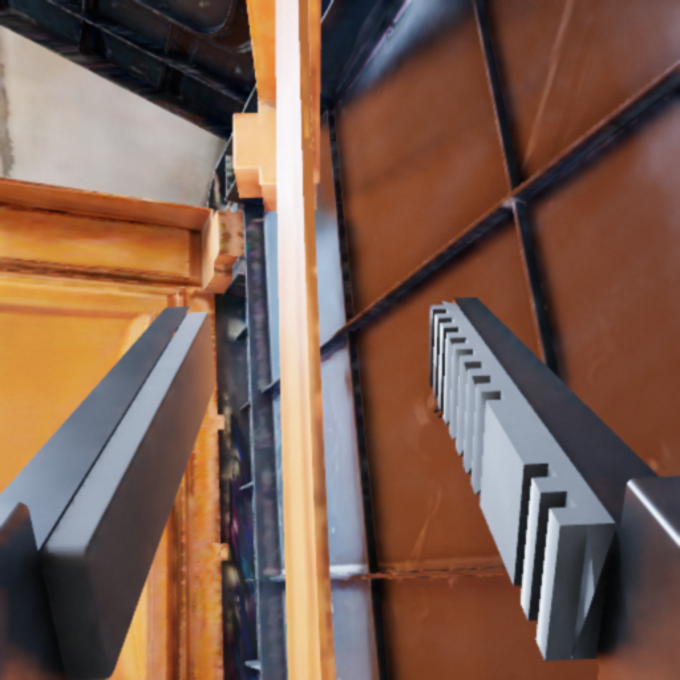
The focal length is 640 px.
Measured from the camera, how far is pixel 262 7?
0.945 feet

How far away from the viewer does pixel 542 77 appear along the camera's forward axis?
0.204 meters

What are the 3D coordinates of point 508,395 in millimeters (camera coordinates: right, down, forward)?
(17, 5, 64)

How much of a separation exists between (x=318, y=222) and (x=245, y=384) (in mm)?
147

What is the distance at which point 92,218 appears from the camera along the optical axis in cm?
44.5

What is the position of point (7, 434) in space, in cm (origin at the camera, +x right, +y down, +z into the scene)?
(-19.4, 5.5, 37.5)

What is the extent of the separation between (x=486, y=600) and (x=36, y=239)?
0.359m

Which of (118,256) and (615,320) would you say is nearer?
(615,320)

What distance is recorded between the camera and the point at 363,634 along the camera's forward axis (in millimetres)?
283

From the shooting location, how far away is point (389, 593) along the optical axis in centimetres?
26.6

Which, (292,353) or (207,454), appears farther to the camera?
(207,454)

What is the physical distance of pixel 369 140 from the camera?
1.019 ft

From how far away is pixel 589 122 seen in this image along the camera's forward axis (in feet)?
0.609

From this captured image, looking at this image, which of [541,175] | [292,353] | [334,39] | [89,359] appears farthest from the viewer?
[89,359]

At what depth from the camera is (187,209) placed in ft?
1.488

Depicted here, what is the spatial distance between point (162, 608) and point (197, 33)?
0.356 metres

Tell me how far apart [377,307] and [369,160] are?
3.00 inches
